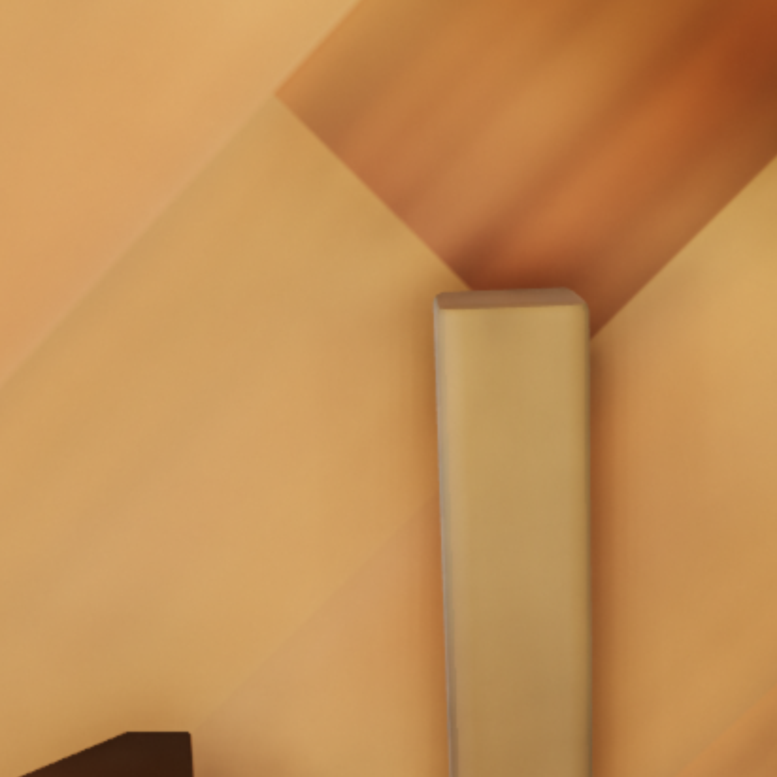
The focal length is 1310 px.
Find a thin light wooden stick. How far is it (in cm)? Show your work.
Position in the image: (517, 564)
Opposite edges: (445, 667), (592, 666)
Apparent span = √((592 − 445)² + (667 − 666)²) = 147 px
Physical span ≈ 1.0 cm
Distance = focal length × physical span / apparent span = 1310 × 1.0 / 147 = 8.9 cm
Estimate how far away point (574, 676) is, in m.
0.093
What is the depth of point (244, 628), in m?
0.102
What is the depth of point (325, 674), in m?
0.103
